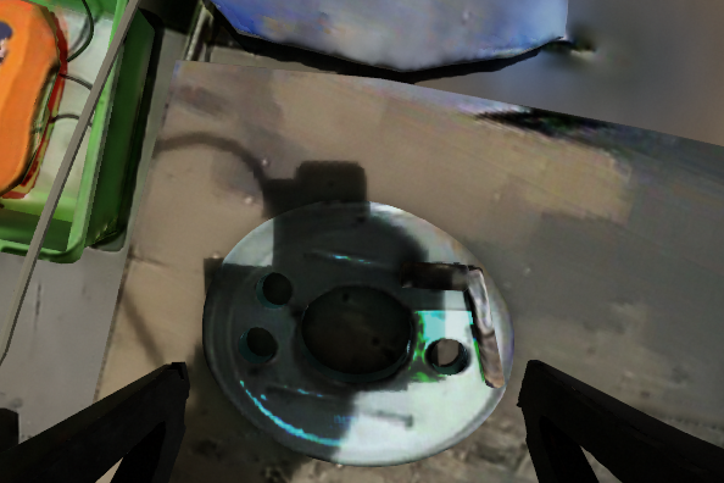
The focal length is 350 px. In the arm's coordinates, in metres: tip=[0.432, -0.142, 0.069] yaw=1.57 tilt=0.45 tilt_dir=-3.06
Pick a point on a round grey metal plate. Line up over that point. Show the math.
Round grey metal plate: at (345, 234)
Going straight down, the gripper lands at: (358, 304)
Offset right in the picture ≈ -0.008 m
Offset up in the picture ≈ 0.046 m
Picture right, in the arm's axes = (cos(yaw), sin(yaw)) = (cos(1.57), sin(1.57)) = (0.001, 1.000)
Picture up, in the arm's axes = (-sin(yaw), cos(yaw)) = (-1.000, 0.001)
Move = offset right × picture right + offset up × picture up = -0.008 × (0.001, 1.000) + 0.046 × (-1.000, 0.001) = (-0.046, -0.008) m
New position = tip + move = (0.432, -0.142) + (-0.046, -0.008) = (0.386, -0.150) m
Distance to move = √((-0.046)² + (-0.008)²) = 0.047 m
Already lined up (within 0.02 m)? 0.047 ≥ 0.02, so no
